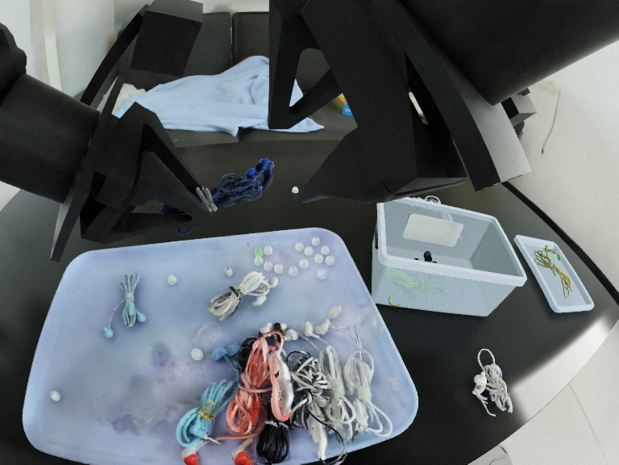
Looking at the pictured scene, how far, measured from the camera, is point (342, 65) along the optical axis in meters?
0.064

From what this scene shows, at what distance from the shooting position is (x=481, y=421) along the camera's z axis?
0.173 meters

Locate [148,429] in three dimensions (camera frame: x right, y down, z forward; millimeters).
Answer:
(-133, 164, 154)

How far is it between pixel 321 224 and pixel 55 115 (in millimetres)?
343

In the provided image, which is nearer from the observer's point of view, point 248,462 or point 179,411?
point 248,462

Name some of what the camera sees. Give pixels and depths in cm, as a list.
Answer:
- clear plastic box (472,272): 22.2 cm
- knotted white earphones (496,383): 18.4 cm
- pink earphones (242,400): 17.0 cm
- sky blue earphones (211,395): 16.9 cm
- navy earphones (211,198): 18.3 cm

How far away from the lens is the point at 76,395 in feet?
0.505

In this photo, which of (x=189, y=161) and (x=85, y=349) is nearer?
(x=85, y=349)

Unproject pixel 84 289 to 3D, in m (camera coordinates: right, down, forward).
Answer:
(-0.282, 0.071, 0.250)

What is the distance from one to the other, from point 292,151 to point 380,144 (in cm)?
55.9

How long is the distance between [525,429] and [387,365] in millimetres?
746

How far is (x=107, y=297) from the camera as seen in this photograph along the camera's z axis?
249 millimetres

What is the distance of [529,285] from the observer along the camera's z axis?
1.024 feet

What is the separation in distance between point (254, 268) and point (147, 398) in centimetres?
18.7

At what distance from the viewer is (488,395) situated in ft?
0.637

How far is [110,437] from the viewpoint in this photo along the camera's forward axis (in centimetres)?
13.7

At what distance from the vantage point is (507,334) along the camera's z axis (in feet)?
0.817

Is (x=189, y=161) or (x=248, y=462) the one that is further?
(x=189, y=161)
